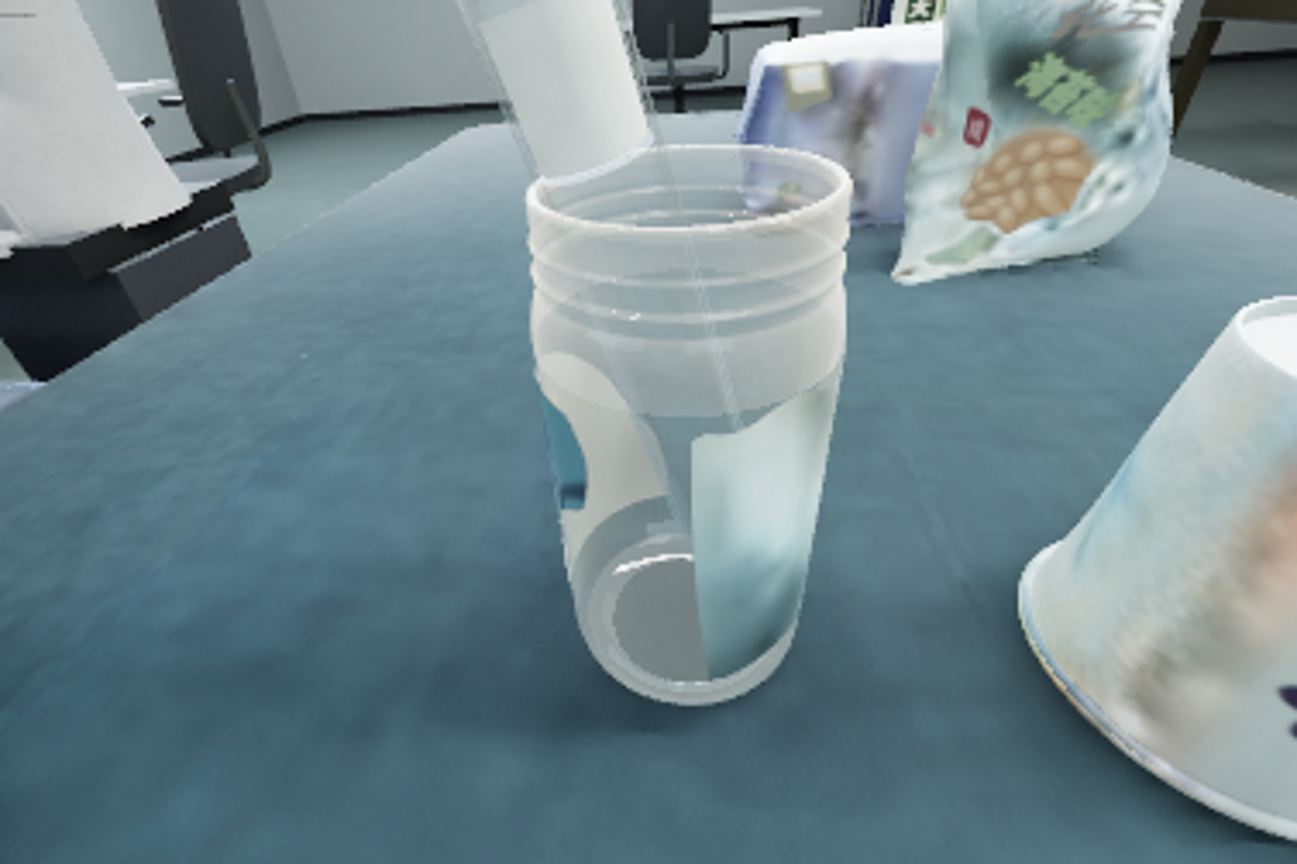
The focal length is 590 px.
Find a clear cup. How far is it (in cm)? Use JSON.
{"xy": [703, 538], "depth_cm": 10.1}
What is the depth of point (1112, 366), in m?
0.243
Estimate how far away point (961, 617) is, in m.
0.153
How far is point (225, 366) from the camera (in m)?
0.297
